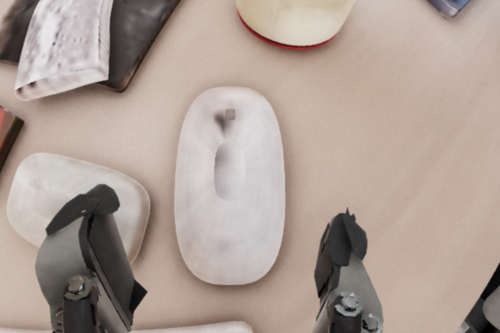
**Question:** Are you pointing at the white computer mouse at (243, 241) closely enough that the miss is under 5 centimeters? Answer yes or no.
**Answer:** yes

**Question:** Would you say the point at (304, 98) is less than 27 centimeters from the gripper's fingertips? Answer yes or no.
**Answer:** yes

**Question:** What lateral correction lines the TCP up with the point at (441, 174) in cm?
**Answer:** 17.1 centimeters to the right or so.

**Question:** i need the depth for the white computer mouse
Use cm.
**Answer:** Estimated at 16.4 centimeters.

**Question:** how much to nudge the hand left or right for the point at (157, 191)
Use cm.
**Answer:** Estimate: 4.8 centimeters to the left.

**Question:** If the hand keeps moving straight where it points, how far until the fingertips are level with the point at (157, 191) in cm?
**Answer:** 6.0 centimeters.

